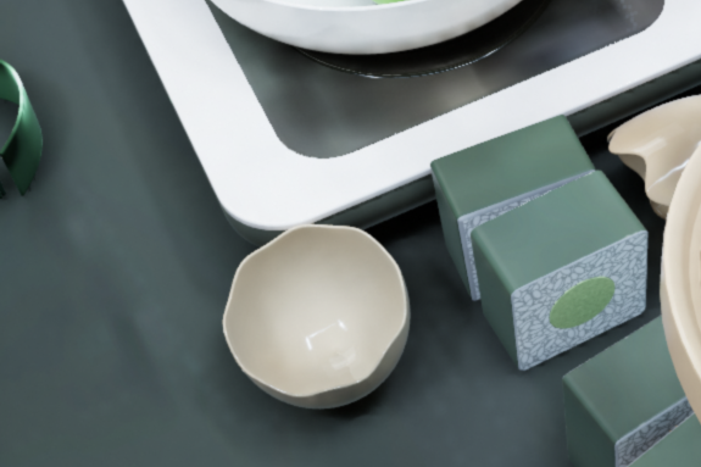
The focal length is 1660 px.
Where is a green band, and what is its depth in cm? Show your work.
Pixel: (27, 149)
Endpoints: (21, 81), (21, 196)
Span in the image = 196 − 81 = 115 px
Real span ≈ 3.2 cm
Distance = focal length × real span ÷ span in the image = 1660 × 3.2 ÷ 115 = 46.2 cm
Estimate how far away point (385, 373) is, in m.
0.399
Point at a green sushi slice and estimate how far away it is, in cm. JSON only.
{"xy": [578, 237], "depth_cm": 39.8}
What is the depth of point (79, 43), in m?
0.510
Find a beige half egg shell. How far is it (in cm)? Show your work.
Pixel: (305, 287)
Endpoints: (241, 368), (398, 265)
Span in the image = √((398 − 241)² + (368 − 265)²) = 188 px
Real span ≈ 4.5 cm
Distance = focal length × real span ÷ span in the image = 1660 × 4.5 ÷ 188 = 39.7 cm
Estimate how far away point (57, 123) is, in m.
0.489
